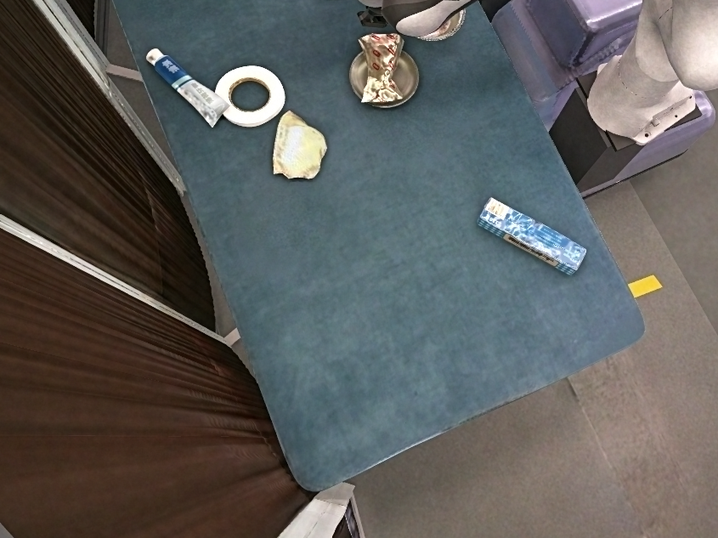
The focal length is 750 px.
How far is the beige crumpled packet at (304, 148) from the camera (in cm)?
138.2
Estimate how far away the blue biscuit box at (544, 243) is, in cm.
134.1
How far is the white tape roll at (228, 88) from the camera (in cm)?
140.6
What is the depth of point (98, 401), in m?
0.571
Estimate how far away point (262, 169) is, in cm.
140.4
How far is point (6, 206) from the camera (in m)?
0.866
